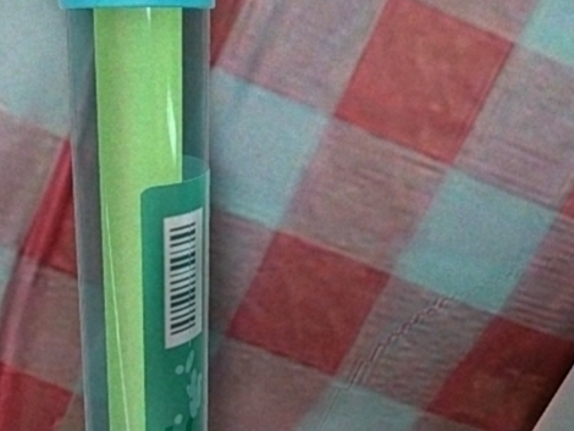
How far from the camera would you say the long toy near [148, 10] is?
(1) 6.5 cm
(2) 9.3 cm
-> (2)
Who is nearer to the camera, the spot at [232, 37] or the spot at [434, 424]?
(1) the spot at [434, 424]
(2) the spot at [232, 37]
-> (2)
Distance from the long toy near [148, 10] to the spot at [232, 37]?
(1) 1.7 cm
(2) 3.5 cm
-> (2)
What distance separates the spot at [514, 243] from the camera?
(1) 15.8 cm
(2) 24.7 cm
-> (1)
For this image, is the spot at [188, 363] less than 6.1 cm away from the camera?
(1) Yes
(2) No
-> (2)
